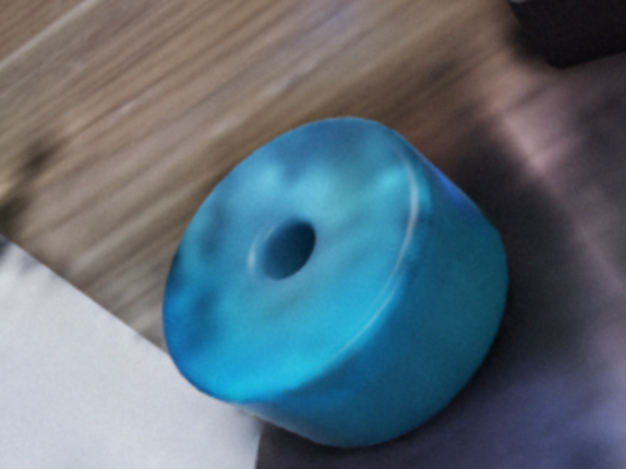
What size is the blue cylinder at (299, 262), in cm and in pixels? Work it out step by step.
Actual span ~ 5.9 cm
Endpoints: (216, 187), (450, 400)
Span in the image = sqrt((450 - 216)**2 + (400 - 187)**2) = 316 px
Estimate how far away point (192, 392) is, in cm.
28.7
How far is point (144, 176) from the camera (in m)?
0.348
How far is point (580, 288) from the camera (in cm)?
24.8
